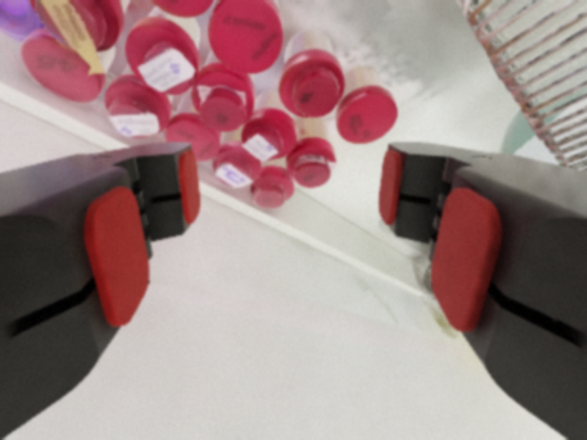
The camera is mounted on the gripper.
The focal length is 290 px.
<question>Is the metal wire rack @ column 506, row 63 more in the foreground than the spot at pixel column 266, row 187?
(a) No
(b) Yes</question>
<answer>b</answer>
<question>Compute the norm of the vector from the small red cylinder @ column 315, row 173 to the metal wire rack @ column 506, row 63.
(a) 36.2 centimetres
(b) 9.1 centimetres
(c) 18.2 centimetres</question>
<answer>c</answer>
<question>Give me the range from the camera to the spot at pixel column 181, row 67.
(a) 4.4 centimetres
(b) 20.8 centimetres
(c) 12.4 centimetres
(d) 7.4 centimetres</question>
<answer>b</answer>
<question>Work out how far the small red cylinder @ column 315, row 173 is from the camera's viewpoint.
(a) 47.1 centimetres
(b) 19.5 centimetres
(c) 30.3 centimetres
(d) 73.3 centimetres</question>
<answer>c</answer>
